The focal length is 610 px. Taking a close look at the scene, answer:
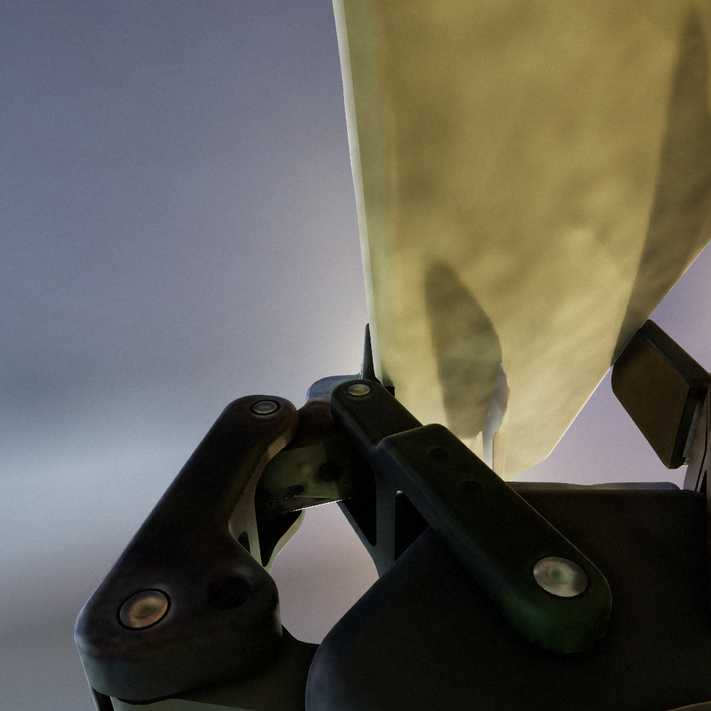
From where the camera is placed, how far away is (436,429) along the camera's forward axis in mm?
100

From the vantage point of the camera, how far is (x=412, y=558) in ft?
0.274

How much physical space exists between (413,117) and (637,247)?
0.188ft

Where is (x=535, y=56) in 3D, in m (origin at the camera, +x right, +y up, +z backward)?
(0.024, 0.040, -0.080)

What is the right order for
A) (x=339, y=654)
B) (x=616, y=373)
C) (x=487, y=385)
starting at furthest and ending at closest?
(x=616, y=373) > (x=487, y=385) > (x=339, y=654)

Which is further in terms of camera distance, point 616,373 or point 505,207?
point 616,373

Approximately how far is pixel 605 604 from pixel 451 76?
6.7 cm

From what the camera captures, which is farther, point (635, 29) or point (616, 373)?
point (616, 373)

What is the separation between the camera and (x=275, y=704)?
72mm

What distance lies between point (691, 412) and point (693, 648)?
69 millimetres

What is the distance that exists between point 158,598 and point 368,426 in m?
0.046

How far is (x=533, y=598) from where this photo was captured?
6.9cm

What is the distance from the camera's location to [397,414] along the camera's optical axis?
4.39 inches

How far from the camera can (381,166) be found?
0.288 ft

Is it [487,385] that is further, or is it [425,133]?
[487,385]

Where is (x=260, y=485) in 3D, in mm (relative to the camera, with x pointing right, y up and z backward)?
(-18, -25, -116)

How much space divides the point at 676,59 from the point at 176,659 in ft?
0.336

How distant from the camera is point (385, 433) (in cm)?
10.6

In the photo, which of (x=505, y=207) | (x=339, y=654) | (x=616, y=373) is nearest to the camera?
(x=339, y=654)

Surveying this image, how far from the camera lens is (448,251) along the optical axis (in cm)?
10.2

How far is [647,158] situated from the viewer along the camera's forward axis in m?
0.098

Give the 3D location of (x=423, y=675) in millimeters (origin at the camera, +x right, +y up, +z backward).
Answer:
(7, -35, -67)
